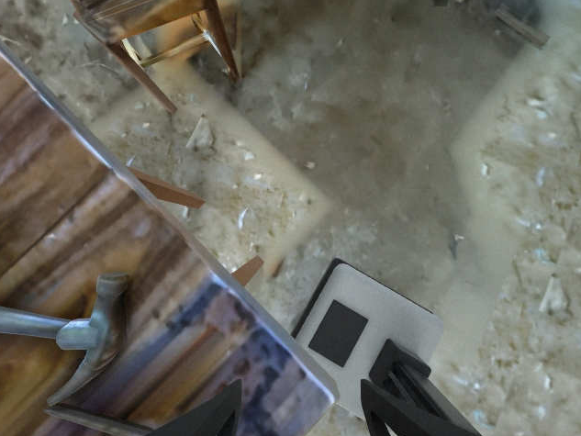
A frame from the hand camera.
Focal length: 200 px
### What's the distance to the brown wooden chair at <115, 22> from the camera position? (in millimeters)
599 millimeters, roughly.

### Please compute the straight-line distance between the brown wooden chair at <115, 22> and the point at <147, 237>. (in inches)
Best guess: 30.9 inches.

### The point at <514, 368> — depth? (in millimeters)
946 millimeters, roughly.

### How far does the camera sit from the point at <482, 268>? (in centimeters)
I'd estimate 97.8 centimeters.

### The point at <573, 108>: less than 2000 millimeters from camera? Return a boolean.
True

